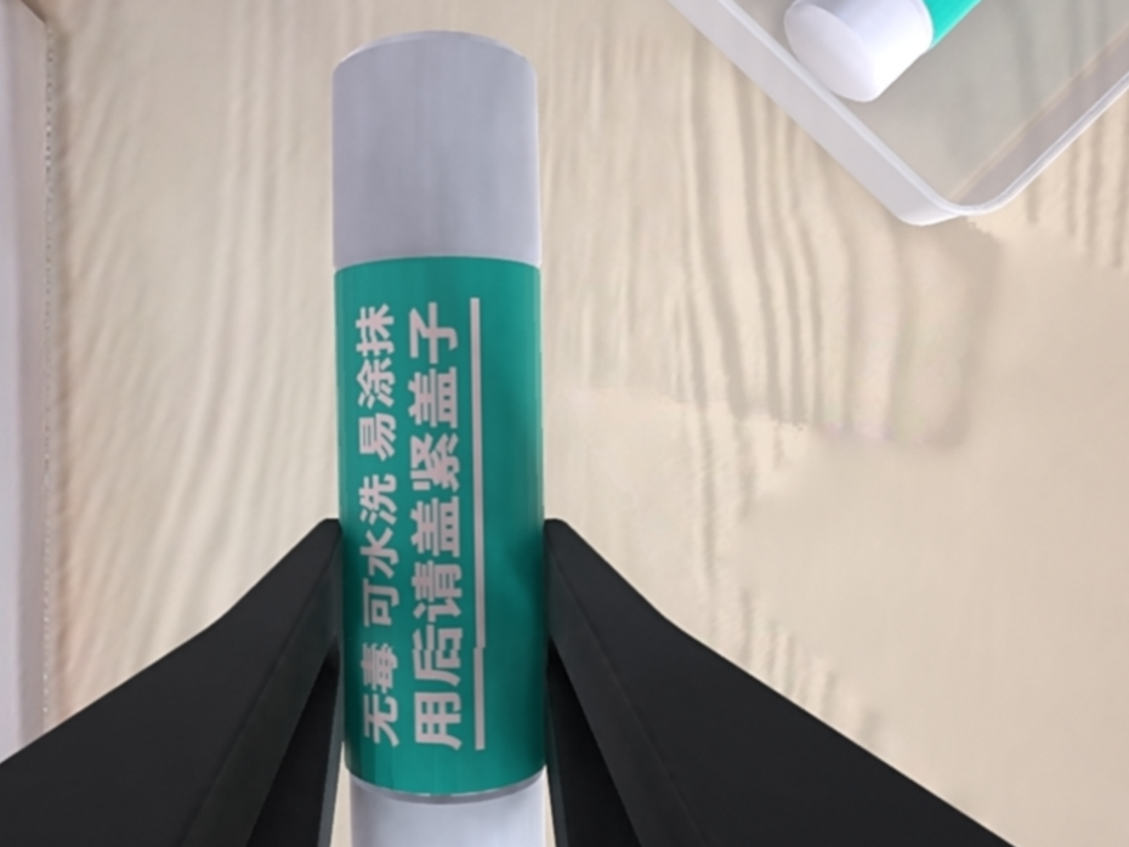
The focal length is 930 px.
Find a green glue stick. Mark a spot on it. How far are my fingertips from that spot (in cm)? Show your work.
Where the fingertips would meet: pixel (442, 558), depth ≈ 11.8 cm
Green glue stick: pixel (420, 337), depth ≈ 10.1 cm
Ahead = object depth − fingertip depth = 10.1 − 11.8 = -1.7 cm
Right of the fingertips ≈ -0.2 cm
Down from the fingertips ≈ -2.6 cm
Distance = √(ahead² + right² + down²) = √((-1.7)² + (-0.2)² + (-2.6)²) = 3.1 cm
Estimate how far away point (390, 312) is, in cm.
10.2
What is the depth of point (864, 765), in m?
0.06
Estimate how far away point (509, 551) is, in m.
0.10
